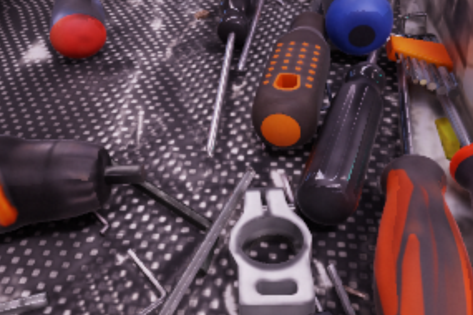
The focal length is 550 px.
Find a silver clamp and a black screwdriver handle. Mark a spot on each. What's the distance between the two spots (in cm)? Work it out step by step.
Silver clamp: at (294, 287), depth ≈ 18.6 cm
Black screwdriver handle: at (324, 176), depth ≈ 20.5 cm
Difference in the image plane ≈ 3.8 cm
Depth difference = 20.5 - 18.6 = 1.9 cm
Distance = sqrt(difference in the image plane^2 + depth difference^2) = sqrt(3.8^2 + 1.9^2) = 4.2 cm
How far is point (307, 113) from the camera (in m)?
0.23
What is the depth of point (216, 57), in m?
0.32
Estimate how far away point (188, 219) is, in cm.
22.1
